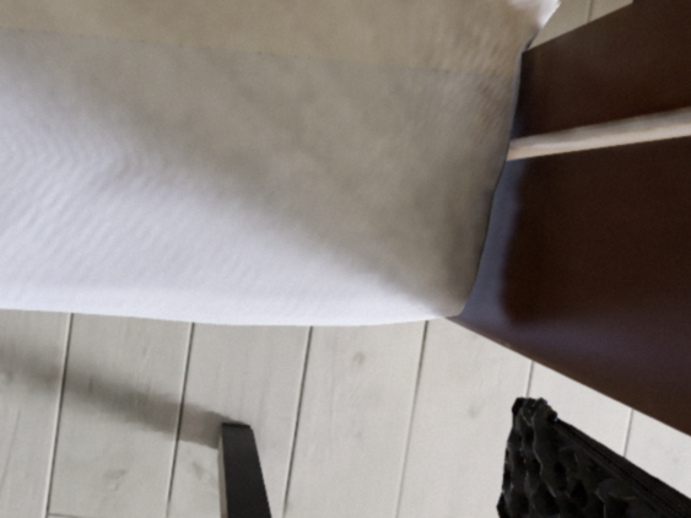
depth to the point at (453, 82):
38 cm
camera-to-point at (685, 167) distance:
26 cm
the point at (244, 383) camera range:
87 cm
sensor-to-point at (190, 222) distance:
35 cm
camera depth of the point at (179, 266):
35 cm
